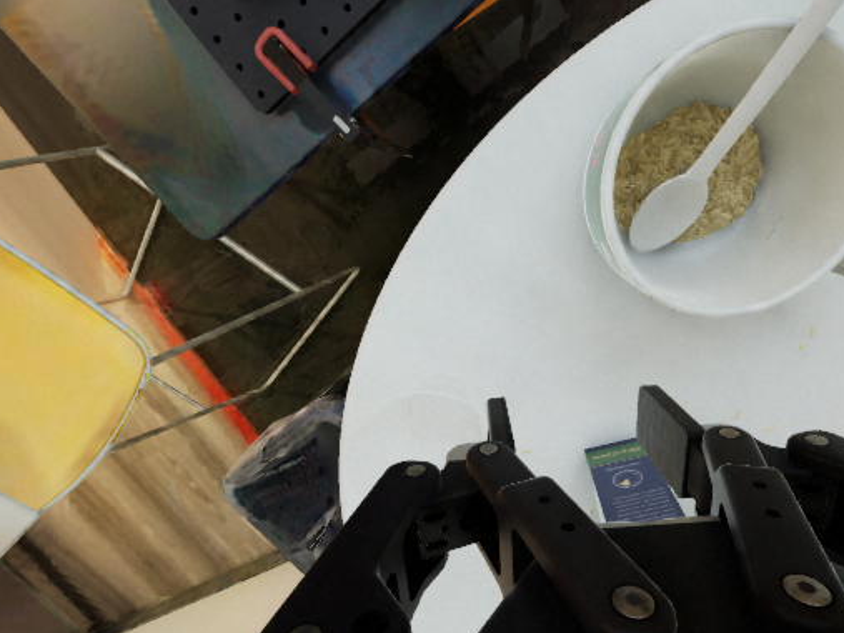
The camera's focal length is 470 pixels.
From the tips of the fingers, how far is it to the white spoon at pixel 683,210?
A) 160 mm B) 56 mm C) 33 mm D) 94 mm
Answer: A) 160 mm
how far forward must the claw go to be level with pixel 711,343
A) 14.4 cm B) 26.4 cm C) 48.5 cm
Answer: A) 14.4 cm
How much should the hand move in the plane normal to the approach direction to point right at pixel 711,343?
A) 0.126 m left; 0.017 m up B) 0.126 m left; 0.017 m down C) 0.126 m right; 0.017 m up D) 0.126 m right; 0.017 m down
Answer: D) 0.126 m right; 0.017 m down
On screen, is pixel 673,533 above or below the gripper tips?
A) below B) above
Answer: A) below
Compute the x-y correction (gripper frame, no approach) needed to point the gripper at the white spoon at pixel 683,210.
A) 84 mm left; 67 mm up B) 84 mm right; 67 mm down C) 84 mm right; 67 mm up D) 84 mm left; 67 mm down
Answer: C) 84 mm right; 67 mm up
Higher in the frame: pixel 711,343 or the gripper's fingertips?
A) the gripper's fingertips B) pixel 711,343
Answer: B) pixel 711,343
